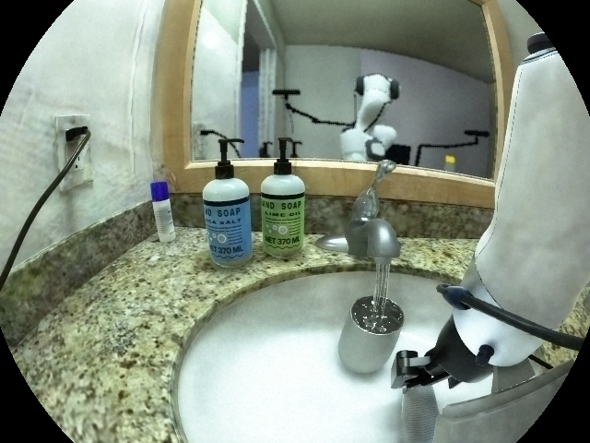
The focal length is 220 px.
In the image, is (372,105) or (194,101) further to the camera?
(194,101)

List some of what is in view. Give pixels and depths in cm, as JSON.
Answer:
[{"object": "silver metal cup", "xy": [356, 336], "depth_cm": 24.7}, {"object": "tap handle", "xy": [366, 199], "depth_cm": 33.1}, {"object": "black power cord", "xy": [69, 135], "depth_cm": 17.0}, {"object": "blue soap pump bottle", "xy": [233, 232], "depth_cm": 28.3}, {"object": "green soap pump bottle", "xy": [279, 234], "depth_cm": 31.7}]

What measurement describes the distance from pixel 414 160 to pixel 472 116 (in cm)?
19.4

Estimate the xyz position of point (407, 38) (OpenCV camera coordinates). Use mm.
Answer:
(229, -374, 285)

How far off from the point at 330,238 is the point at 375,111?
25.6 cm

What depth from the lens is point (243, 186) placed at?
284mm

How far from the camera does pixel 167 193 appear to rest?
36.0 cm

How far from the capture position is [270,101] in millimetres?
364

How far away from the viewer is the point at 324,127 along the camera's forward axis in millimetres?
373

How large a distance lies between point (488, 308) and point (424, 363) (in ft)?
0.460

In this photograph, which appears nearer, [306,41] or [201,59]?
[306,41]

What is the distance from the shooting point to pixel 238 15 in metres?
0.296

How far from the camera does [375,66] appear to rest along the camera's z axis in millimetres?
320

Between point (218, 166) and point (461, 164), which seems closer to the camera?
point (218, 166)

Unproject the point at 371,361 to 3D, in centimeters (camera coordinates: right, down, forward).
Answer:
(10.6, 19.4, 24.4)

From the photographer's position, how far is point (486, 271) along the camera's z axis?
8.3cm

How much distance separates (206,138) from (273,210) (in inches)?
9.28

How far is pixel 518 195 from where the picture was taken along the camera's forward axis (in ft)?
0.187
